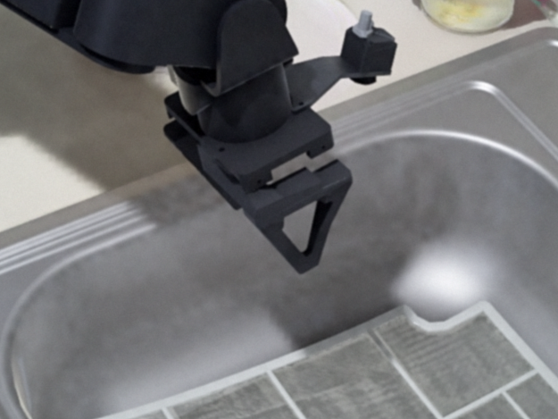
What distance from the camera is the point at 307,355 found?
1278 millimetres

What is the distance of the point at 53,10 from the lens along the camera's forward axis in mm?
1003

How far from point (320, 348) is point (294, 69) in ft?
0.842

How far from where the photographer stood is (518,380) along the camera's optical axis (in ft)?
4.179

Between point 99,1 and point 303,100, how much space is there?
0.521ft

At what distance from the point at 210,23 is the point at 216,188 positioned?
7.15 inches

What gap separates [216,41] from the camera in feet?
3.319

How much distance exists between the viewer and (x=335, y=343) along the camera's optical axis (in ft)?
4.226

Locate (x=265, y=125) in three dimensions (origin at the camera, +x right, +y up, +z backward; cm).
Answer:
(-0.8, 5.0, -106.3)

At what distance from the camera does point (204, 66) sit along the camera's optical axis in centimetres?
101.7

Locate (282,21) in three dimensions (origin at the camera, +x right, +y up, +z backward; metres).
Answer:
(0.002, 0.107, -1.018)

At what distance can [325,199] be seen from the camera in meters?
1.073

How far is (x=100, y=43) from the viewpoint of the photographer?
98.7 centimetres

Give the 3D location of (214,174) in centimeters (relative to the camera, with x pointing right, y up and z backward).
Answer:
(-3.9, 2.1, -108.7)

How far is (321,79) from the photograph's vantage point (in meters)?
1.095
